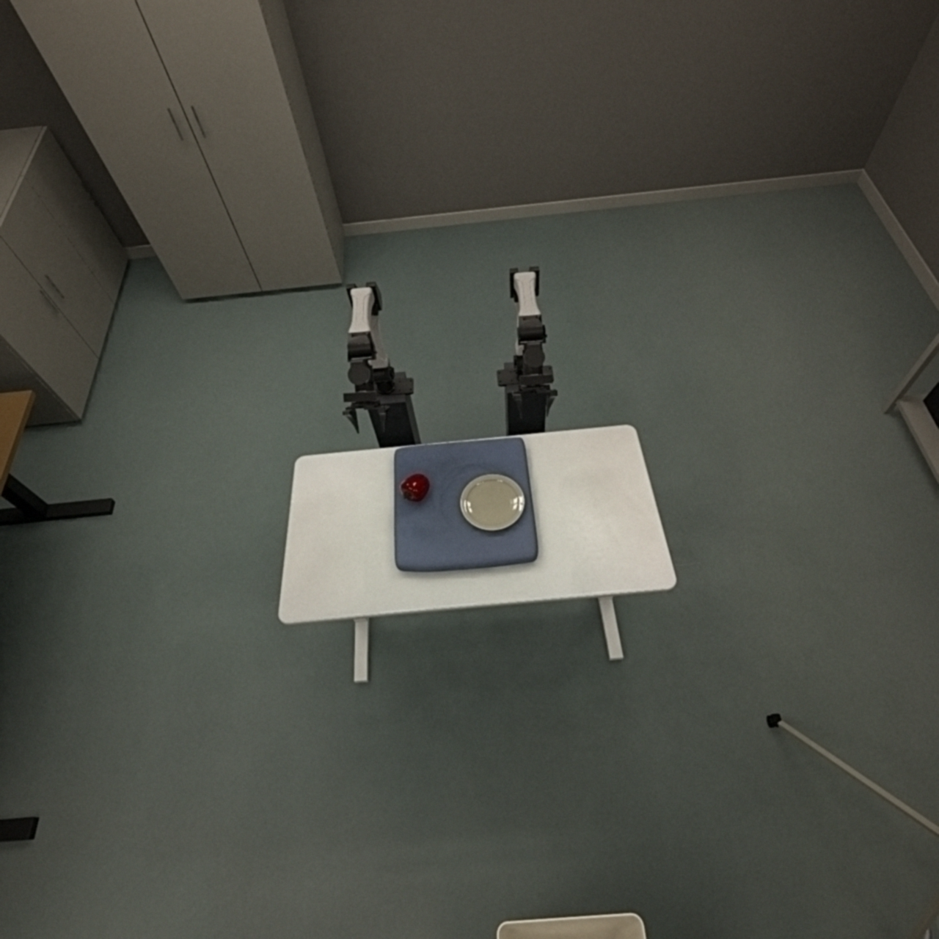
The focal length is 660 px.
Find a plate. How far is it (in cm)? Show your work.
Position in the image: (490, 498)
Edge pixels: (460, 502), (524, 502)
Size in pixels = 524 − 460 = 64 px
Physical size ≈ 19.5 cm
Distance = focal length × physical size ÷ size in pixels = 660 × 19.5 ÷ 64 = 201.1 cm
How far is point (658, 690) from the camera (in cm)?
246.2
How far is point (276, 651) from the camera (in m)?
2.636
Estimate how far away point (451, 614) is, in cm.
267.1
